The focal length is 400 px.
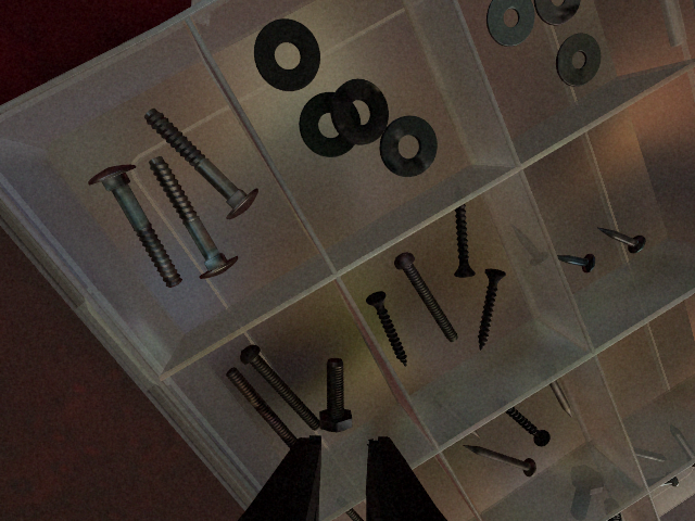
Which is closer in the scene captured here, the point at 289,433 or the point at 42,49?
the point at 42,49

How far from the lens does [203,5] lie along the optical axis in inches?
2.98

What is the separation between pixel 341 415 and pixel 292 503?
0.198 feet

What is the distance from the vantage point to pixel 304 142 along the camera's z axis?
10.7 centimetres

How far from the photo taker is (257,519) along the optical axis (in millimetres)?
58

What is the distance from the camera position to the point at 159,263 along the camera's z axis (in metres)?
0.104

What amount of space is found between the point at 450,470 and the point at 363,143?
0.304ft

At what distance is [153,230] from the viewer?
0.337ft

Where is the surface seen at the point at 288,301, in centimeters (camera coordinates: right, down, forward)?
(-1.4, 0.9, 9.2)

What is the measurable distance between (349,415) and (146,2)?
12.2cm

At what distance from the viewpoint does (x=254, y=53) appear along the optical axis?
0.099 m

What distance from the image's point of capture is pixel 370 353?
0.416ft

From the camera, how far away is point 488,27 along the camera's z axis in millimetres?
109

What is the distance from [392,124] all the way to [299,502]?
0.295ft

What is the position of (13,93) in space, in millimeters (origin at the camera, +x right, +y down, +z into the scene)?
(-79, -40, 96)

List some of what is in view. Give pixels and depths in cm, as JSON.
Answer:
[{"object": "dark machine screw", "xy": [252, 393], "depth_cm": 11.9}, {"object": "carriage bolt", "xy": [180, 142], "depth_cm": 9.8}, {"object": "dark grey washer", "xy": [427, 143], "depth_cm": 11.2}, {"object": "dark hex bolt", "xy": [335, 409], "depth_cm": 12.1}]

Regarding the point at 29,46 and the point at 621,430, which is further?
the point at 621,430
